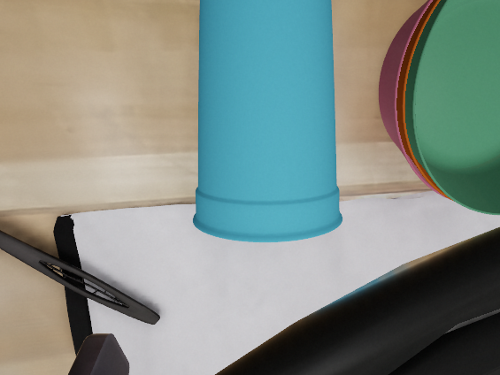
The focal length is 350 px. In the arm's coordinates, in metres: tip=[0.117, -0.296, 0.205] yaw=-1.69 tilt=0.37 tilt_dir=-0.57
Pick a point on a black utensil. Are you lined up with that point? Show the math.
Black utensil: pixel (130, 304)
Going straight down, the gripper lands at: (245, 200)
Gap right in the image ~ -0.075 m
Gap up in the image ~ -0.061 m
Image right, in the arm's axes = (cos(yaw), sin(yaw)) = (cos(-1.69), sin(-1.69)) = (-0.119, -0.993)
Image up, in the arm's axes = (-sin(yaw), cos(yaw)) = (0.993, -0.119)
Move = gap right * image right + gap up * image up = -0.075 * (-0.119, -0.993) + (-0.061) * (0.993, -0.119) = (-0.052, 0.082) m
Goal = tip + move = (0.117, -0.296) + (-0.052, 0.082) = (0.065, -0.214) m
Distance to move = sqrt((-0.052)**2 + 0.082**2) = 0.097 m
Lined up (within 0.02 m)? 0.097 >= 0.02, so no
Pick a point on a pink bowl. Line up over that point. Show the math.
Pink bowl: pixel (399, 52)
Going straight down, the gripper lands at: (245, 200)
Gap right in the image ~ 0.071 m
Gap up in the image ~ 0.082 m
Image right, in the arm's axes = (cos(yaw), sin(yaw)) = (cos(-1.69), sin(-1.69)) = (-0.119, -0.993)
Image up, in the arm's axes = (-sin(yaw), cos(yaw)) = (0.993, -0.119)
Move = gap right * image right + gap up * image up = 0.071 * (-0.119, -0.993) + 0.082 * (0.993, -0.119) = (0.073, -0.080) m
Goal = tip + move = (0.117, -0.296) + (0.073, -0.080) = (0.190, -0.376) m
Distance to move = sqrt(0.073**2 + (-0.080)**2) = 0.108 m
Already lined up (within 0.02 m)? 0.108 >= 0.02, so no
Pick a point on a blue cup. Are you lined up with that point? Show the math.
Blue cup: pixel (288, 141)
Going straight down, the gripper lands at: (245, 200)
Gap right in the image ~ 0.015 m
Gap up in the image ~ 0.047 m
Image right, in the arm's axes = (cos(yaw), sin(yaw)) = (cos(-1.69), sin(-1.69)) = (-0.119, -0.993)
Image up, in the arm's axes = (-sin(yaw), cos(yaw)) = (0.993, -0.119)
Move = gap right * image right + gap up * image up = 0.015 * (-0.119, -0.993) + 0.047 * (0.993, -0.119) = (0.045, -0.020) m
Goal = tip + move = (0.117, -0.296) + (0.045, -0.020) = (0.162, -0.316) m
Distance to move = sqrt(0.045**2 + (-0.020)**2) = 0.049 m
Lined up (within 0.02 m)? 0.049 >= 0.02, so no
